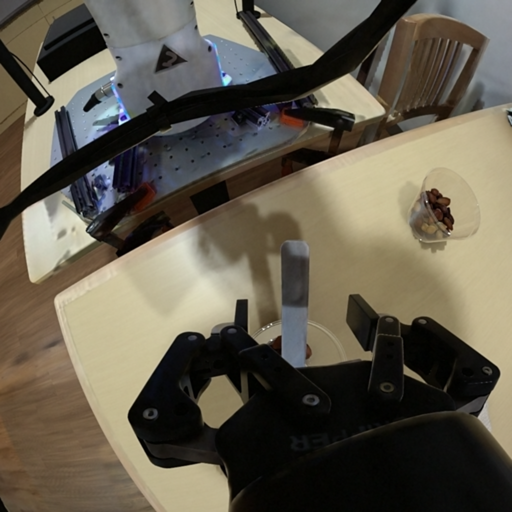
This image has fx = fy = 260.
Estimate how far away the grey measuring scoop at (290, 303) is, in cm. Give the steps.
Actual size ≈ 2.0 cm
Edges: (281, 303), (308, 303)
Size in the image = 308 − 281 = 27 px
Depth = focal length × actual size ÷ size in the image = 260 × 2.0 ÷ 27 = 19.3 cm
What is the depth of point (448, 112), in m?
0.646
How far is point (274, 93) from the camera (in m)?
0.065
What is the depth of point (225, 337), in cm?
11.0
